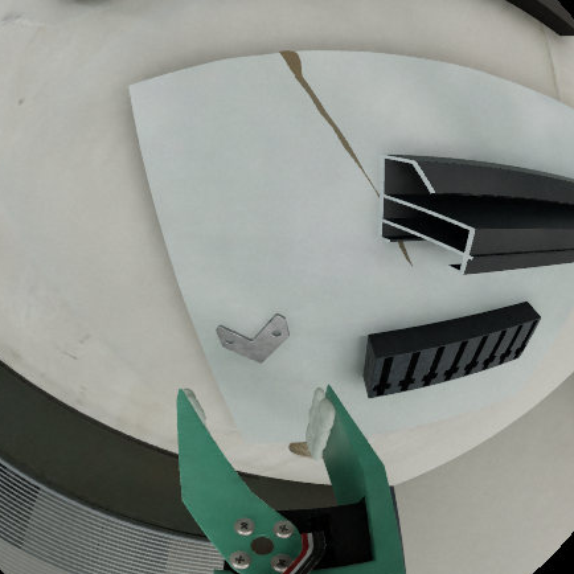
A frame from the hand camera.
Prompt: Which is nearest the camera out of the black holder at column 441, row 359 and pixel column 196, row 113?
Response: pixel column 196, row 113

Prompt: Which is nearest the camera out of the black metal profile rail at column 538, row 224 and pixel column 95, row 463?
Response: black metal profile rail at column 538, row 224

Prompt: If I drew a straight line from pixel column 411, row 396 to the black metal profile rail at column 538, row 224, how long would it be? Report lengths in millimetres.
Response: 148

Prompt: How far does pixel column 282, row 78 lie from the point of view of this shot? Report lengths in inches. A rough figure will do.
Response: 3

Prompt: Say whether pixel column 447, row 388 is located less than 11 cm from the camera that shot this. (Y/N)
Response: N

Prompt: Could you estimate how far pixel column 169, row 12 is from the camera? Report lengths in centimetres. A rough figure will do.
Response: 6

